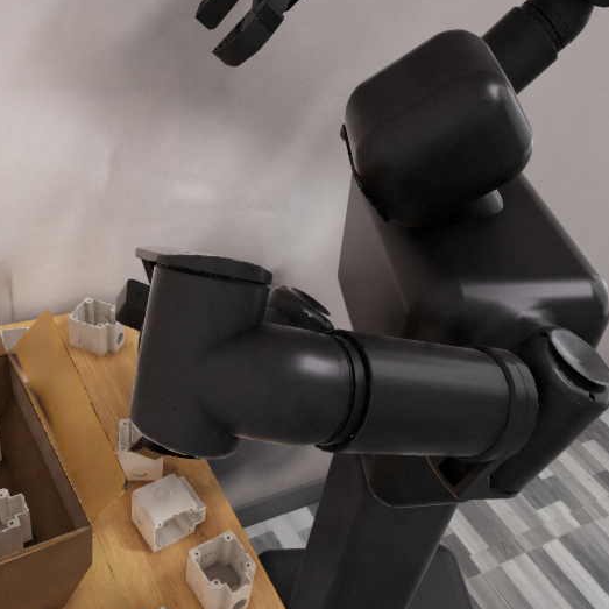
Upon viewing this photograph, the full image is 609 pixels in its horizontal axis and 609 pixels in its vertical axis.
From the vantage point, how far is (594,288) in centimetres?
65.9

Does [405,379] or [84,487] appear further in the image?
[84,487]

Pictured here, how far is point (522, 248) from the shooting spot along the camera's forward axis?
2.256ft

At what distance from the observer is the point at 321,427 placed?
455mm

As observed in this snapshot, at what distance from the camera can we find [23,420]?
884 millimetres

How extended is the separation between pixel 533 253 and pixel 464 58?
7.33 inches

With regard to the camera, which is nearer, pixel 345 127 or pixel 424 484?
pixel 345 127

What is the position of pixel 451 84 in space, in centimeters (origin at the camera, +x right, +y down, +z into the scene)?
(12.4, -18.5, 62.3)

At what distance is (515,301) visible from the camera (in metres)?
0.640

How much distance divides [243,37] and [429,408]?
476mm

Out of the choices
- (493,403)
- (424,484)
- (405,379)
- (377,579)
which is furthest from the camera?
(377,579)

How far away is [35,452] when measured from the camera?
85.4cm

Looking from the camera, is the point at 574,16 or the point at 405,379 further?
the point at 574,16

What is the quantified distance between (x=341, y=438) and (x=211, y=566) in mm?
436

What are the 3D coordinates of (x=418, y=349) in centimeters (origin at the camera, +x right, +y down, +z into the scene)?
(8.0, 3.2, 51.0)

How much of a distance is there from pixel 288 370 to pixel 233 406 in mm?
40

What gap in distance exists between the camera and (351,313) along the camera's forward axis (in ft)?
2.891

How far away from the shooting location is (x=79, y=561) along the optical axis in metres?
0.732

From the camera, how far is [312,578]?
1171 millimetres

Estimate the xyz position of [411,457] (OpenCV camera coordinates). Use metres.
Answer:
(0.122, 0.173, 0.821)

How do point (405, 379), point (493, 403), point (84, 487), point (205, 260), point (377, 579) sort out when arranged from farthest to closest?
point (377, 579)
point (84, 487)
point (493, 403)
point (405, 379)
point (205, 260)

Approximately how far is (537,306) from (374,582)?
56.7 centimetres

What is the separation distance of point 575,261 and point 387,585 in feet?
1.941
